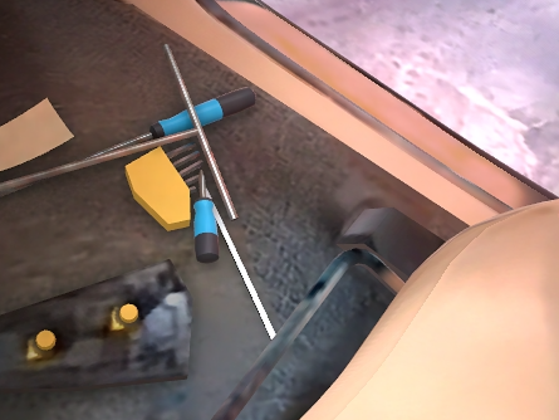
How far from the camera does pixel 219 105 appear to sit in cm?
80.6

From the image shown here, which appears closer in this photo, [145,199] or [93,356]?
[93,356]

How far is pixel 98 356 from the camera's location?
0.67 meters

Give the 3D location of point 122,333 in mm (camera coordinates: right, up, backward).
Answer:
(-125, -98, -685)

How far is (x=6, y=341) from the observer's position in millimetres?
661

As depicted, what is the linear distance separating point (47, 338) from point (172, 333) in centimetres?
9.8

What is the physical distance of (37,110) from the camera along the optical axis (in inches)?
30.50

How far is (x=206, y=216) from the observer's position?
2.449 ft

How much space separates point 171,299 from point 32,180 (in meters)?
0.16

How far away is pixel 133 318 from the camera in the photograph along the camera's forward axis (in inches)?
27.05

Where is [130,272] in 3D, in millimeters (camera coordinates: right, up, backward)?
(-123, -51, -712)

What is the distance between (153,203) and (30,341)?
15.8 cm

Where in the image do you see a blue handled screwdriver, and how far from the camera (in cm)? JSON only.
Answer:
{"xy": [244, 96], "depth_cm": 81.7}

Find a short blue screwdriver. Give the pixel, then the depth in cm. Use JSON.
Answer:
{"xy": [201, 208], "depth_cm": 75.3}

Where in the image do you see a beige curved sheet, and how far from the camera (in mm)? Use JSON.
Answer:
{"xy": [35, 133], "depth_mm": 768}

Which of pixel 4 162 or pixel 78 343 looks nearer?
pixel 78 343

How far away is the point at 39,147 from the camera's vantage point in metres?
0.76

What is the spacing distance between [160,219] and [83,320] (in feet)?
0.37

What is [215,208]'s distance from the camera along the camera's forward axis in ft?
2.53

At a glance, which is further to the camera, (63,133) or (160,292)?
(63,133)

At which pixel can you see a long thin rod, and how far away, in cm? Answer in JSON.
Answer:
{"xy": [249, 283], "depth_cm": 74.2}
